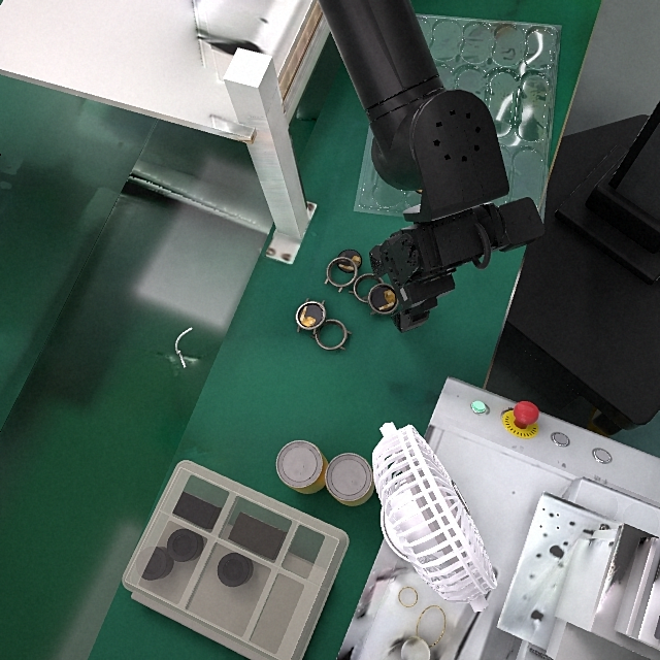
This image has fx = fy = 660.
Determine whether point (x=615, y=406) is positioned farther from the camera than the rectangular container at (x=201, y=526). (yes/no)
Yes.

Determine whether point (x=349, y=113) is positioned farther from the camera than the white desk fan at (x=429, y=504). (yes/no)
Yes.

Determine whether the yellow cans at (x=304, y=468) is positioned farther from the camera than point (x=616, y=135). (yes/no)
No.

